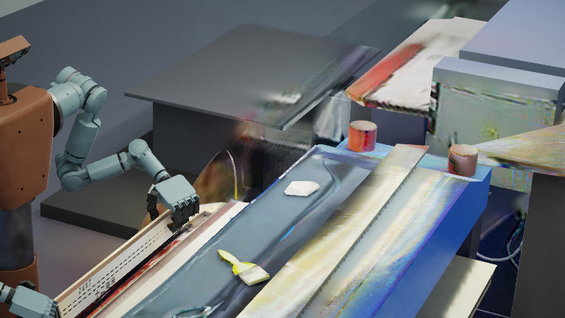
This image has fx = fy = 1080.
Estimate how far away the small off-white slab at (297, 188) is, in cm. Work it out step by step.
True size ≈ 9.3 cm
Endpoints: (286, 188), (318, 188)
Apparent size = 318 − 286 = 32 px
Depth = focal length × true size / apparent size = 1080 × 9.3 / 32 = 313.9 cm
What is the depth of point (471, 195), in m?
3.25
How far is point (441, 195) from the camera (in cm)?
309.5
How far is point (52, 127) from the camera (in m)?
3.14
